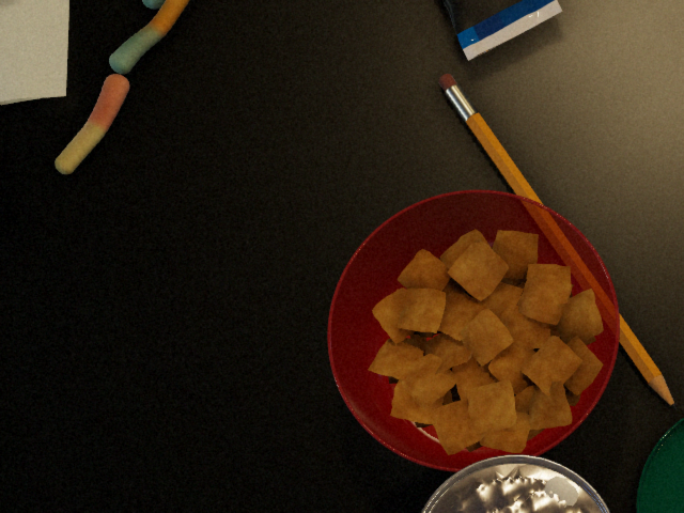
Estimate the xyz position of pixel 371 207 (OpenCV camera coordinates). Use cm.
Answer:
(1.3, -2.1, 114.5)

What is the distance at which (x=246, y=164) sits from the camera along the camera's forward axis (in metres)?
1.161

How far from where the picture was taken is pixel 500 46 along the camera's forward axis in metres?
1.158

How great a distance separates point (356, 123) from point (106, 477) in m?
0.191

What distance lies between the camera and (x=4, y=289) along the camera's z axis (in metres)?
1.162

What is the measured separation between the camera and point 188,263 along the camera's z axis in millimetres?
1152

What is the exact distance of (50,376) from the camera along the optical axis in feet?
3.760

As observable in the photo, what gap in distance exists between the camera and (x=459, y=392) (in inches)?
42.95

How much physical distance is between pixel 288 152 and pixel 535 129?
0.111 metres

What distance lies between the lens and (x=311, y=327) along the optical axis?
3.718 feet

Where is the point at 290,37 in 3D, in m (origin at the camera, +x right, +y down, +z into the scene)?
(-0.023, -0.099, 1.176)

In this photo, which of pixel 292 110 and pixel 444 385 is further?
pixel 292 110

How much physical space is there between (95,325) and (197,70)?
12.6 cm

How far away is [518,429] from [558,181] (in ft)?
0.391

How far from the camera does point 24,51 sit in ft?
3.907
